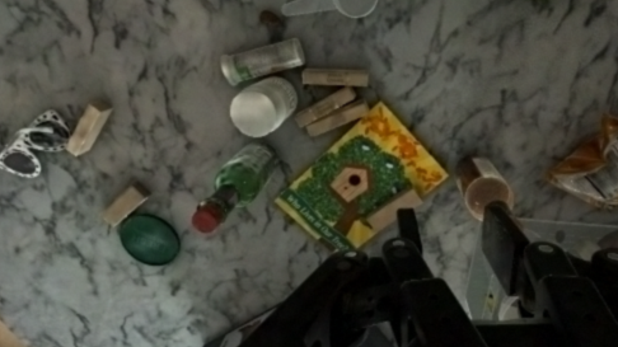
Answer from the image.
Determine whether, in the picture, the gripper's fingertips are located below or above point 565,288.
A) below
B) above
B) above

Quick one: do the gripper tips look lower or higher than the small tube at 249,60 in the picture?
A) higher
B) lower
B) lower

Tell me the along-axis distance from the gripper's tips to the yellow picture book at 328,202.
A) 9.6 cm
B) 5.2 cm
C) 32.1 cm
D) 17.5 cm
C) 32.1 cm

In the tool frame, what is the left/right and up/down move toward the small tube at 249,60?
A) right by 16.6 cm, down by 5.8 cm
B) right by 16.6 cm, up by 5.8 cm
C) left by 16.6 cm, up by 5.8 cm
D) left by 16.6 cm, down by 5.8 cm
C) left by 16.6 cm, up by 5.8 cm

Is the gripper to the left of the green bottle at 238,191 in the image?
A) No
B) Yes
A) No

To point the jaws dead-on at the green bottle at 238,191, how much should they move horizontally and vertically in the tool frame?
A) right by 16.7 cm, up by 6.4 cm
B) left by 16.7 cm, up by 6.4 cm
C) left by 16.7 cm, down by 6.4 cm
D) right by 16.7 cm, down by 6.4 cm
C) left by 16.7 cm, down by 6.4 cm

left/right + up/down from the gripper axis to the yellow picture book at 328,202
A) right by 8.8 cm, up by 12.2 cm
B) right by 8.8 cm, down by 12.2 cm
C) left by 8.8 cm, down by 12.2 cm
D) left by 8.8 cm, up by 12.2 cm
C) left by 8.8 cm, down by 12.2 cm

